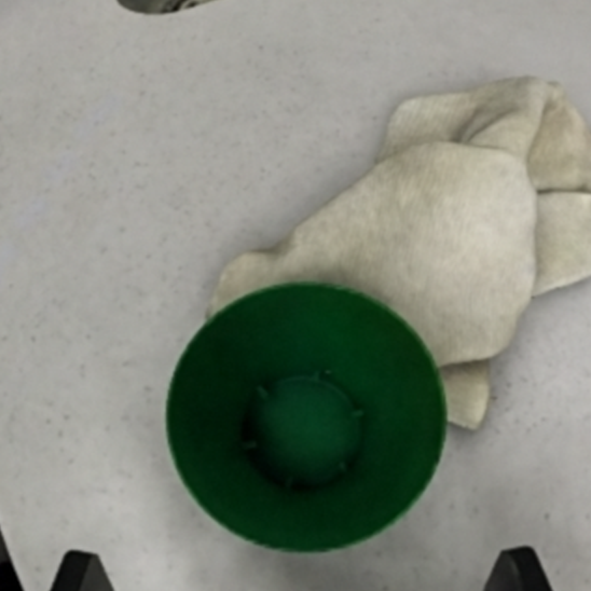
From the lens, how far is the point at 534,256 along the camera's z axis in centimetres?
19.5

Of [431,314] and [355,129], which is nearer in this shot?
[431,314]

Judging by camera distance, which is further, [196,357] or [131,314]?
[131,314]

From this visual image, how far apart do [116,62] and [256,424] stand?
0.24 m

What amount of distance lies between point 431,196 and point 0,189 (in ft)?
0.76

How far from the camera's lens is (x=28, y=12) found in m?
0.30

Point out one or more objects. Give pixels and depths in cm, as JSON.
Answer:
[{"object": "green cup", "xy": [280, 424], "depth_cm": 20.6}]

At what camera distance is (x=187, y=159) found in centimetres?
25.4

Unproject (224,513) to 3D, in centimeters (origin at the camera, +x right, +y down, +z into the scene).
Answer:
(-1.9, 6.2, 13.1)

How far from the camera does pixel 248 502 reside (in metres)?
0.16

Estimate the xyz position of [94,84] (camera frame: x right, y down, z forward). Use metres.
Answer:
(-0.128, -0.128, 0.273)

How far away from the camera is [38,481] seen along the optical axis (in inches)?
7.74

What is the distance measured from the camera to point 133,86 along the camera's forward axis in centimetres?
27.2

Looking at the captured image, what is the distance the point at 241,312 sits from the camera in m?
0.15

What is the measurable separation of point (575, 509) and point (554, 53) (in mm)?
291

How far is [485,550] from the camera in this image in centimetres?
18.9

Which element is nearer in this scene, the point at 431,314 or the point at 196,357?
the point at 196,357

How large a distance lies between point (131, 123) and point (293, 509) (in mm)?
219
